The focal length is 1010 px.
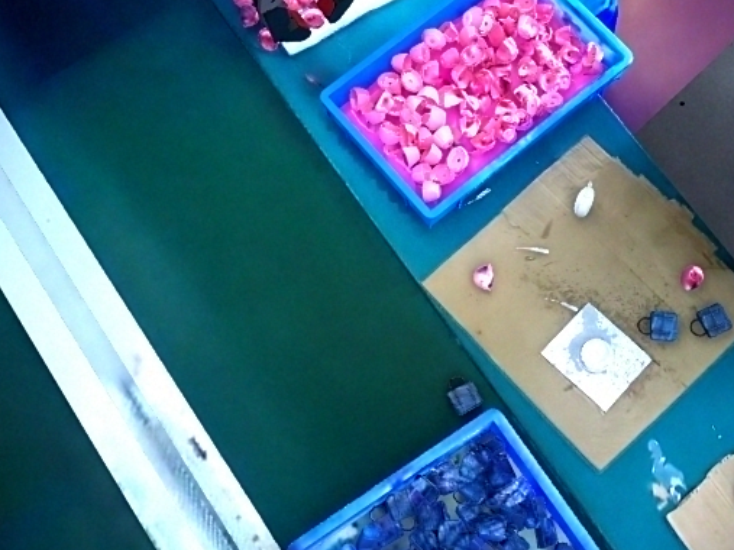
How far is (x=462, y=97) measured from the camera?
1494 mm

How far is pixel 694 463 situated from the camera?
1.403 m

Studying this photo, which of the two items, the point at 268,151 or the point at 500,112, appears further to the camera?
the point at 268,151

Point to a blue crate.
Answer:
[566,3]

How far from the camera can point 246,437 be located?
1465mm

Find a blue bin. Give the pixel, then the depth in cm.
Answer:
[513, 447], 136.9 cm

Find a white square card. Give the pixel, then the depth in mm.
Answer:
(568, 361), 1444 mm

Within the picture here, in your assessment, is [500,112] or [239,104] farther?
[239,104]

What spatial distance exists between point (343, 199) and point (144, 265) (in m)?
0.325

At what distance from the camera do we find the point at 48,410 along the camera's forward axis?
1.490 metres

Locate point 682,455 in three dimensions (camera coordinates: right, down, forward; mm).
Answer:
(436, 249, 1407)

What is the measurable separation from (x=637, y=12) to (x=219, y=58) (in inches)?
47.25

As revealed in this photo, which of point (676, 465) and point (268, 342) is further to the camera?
point (268, 342)

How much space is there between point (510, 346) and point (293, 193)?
1.350 ft

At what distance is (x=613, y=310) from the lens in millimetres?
1467

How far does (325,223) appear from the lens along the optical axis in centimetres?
155.4

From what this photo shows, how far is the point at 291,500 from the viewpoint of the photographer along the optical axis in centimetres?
143.7

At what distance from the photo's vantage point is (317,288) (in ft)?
5.001

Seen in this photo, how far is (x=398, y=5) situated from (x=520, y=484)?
2.562ft

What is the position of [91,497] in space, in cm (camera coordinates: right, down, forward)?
(-39.8, 32.2, 145.1)
